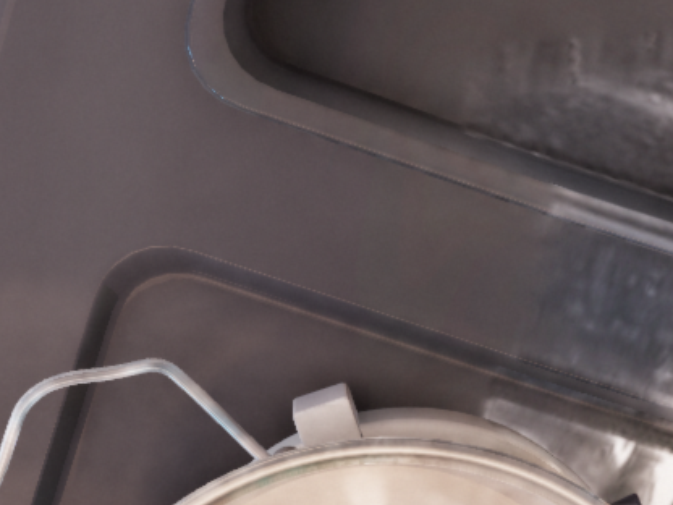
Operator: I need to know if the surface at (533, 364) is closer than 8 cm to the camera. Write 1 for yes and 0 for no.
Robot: 0
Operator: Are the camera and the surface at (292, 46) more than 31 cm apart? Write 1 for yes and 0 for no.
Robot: 0
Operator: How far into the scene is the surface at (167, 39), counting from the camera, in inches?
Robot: Roughly 7.2 in.
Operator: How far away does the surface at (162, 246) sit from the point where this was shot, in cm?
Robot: Roughly 18.8 cm.
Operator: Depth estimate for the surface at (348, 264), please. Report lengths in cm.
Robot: Roughly 18.9 cm.
